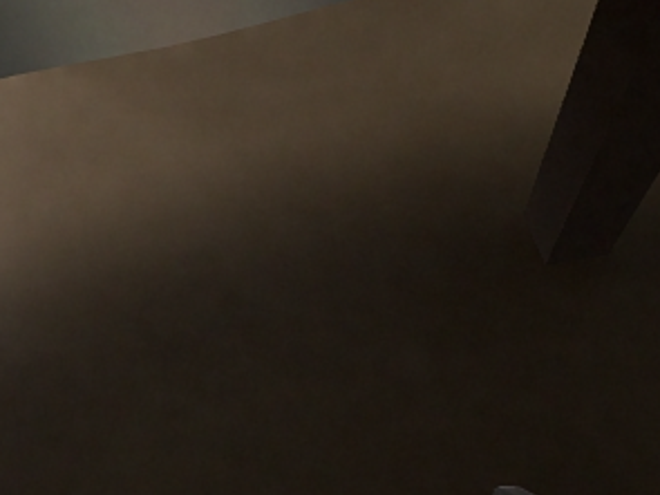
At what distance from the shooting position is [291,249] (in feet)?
2.752

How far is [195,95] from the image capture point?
0.981 meters

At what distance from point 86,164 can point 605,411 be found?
758mm

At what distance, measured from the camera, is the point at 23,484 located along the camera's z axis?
28.07 inches

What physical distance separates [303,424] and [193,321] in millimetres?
187

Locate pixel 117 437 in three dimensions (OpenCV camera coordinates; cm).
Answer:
(-26.3, 22.8, 73.5)

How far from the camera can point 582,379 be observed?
2.466ft

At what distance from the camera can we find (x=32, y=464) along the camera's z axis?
72.3cm

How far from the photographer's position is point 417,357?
0.768m

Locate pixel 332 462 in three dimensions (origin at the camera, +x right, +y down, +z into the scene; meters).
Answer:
(-0.009, 0.229, 0.719)

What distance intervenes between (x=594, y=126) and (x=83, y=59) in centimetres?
48.4

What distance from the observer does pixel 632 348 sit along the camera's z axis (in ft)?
2.511

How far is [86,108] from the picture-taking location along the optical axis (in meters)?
0.986

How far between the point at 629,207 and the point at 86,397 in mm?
660

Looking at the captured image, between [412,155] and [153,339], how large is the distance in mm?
442

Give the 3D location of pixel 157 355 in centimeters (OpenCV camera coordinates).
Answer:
(-22.8, 13.7, 77.9)

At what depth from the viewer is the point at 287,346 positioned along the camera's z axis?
77.9cm
